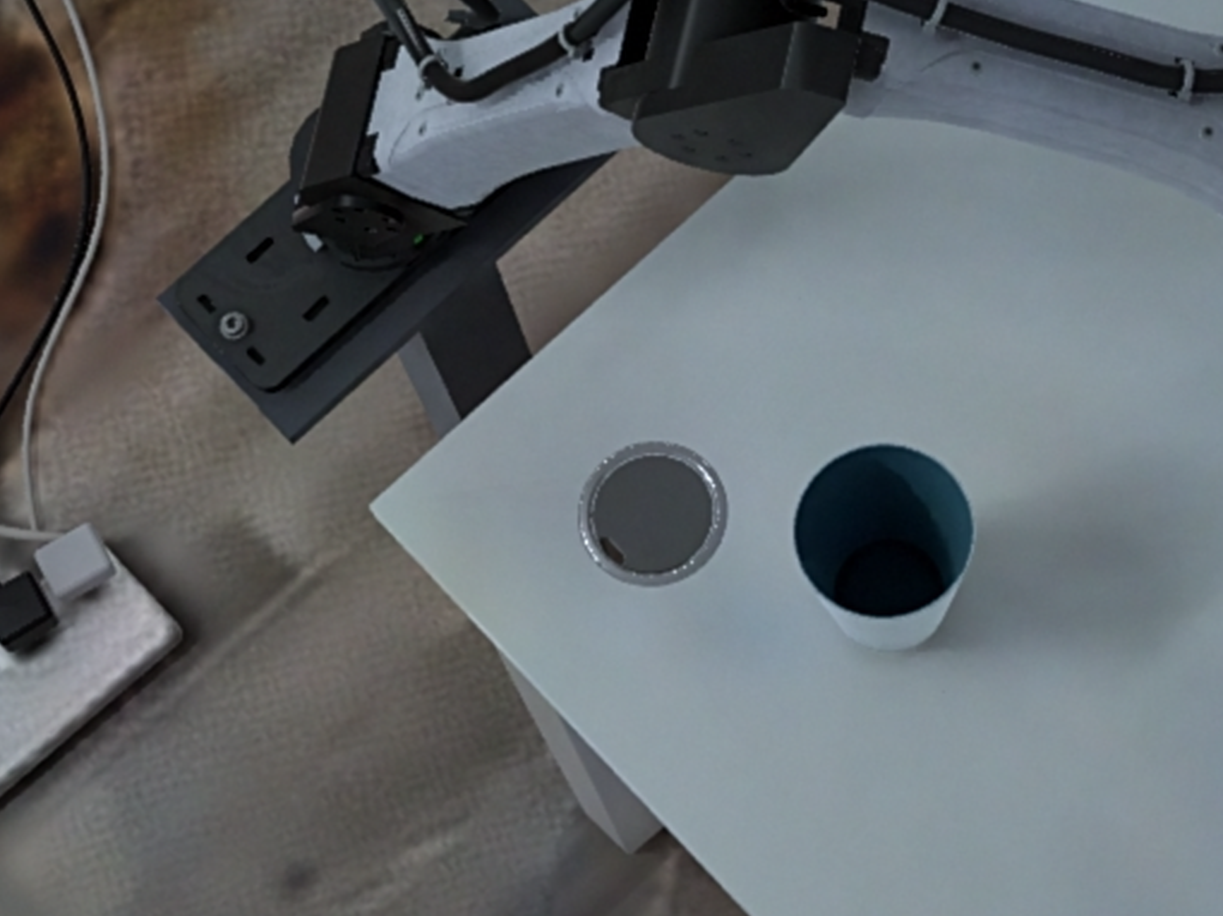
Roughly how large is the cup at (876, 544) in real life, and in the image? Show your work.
Physical span ≈ 8.4 cm
Edges: (837, 623), (923, 451)
Span in the image = √((923 - 837)² + (623 - 451)²) = 192 px
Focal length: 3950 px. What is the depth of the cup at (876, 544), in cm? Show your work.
Distance from the camera = focal length × physical span / span in the image = 3950 × 8.4 / 192 = 172.8 cm
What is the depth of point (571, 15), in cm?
157.4
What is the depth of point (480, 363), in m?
2.02
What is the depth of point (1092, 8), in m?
1.46
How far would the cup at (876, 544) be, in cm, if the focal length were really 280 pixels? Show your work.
Distance from the camera = focal length × physical span / span in the image = 280 × 8.4 / 192 = 12.2 cm
